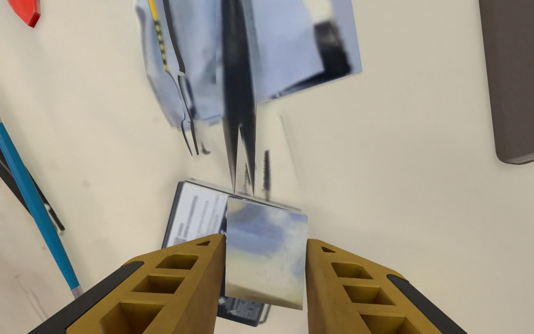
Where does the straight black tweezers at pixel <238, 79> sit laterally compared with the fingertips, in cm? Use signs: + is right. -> -1.6
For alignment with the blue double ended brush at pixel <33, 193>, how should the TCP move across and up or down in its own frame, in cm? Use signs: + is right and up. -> -12.6, 1.2
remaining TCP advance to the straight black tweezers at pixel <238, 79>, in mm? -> 41
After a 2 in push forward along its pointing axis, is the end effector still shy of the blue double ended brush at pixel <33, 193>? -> no
